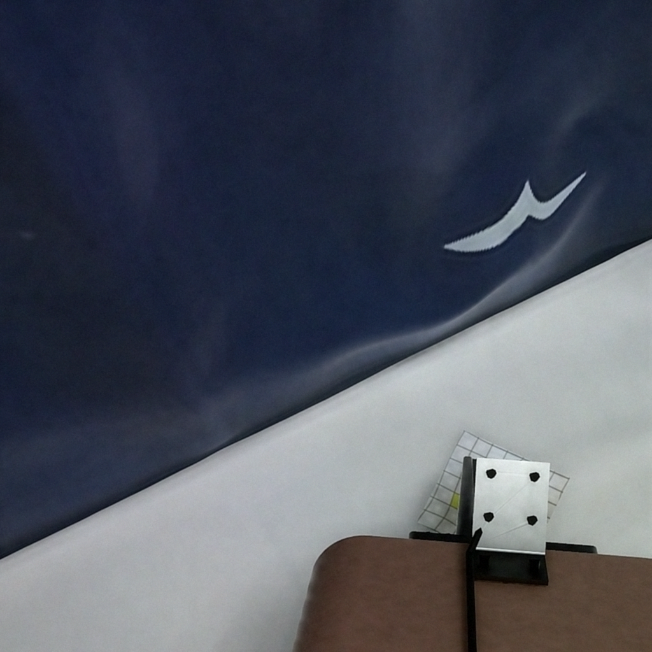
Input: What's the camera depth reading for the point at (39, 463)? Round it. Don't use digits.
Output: Nineteen inches.
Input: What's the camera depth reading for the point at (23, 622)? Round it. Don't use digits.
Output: Twenty-one inches.
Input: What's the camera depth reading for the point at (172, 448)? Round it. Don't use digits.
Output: Twenty-one inches.
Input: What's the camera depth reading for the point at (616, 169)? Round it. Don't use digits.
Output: Twenty-two inches.
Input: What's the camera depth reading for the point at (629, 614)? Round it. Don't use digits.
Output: Fifteen inches.
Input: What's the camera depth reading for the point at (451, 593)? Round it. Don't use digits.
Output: Sixteen inches.
